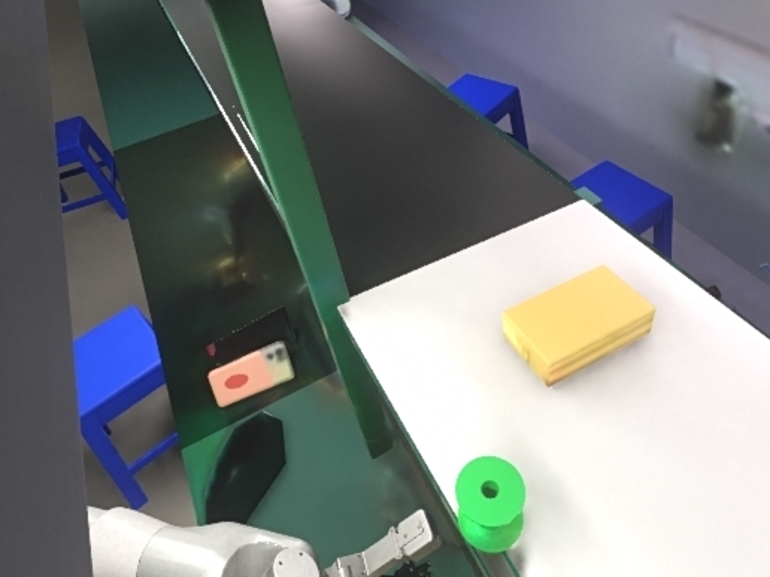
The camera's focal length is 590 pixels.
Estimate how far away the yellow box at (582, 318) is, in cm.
78.8
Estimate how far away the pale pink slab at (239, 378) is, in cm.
123.6
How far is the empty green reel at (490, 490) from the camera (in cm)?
58.4
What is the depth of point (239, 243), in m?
1.690
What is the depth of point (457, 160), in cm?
113.9
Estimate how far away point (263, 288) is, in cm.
154.4
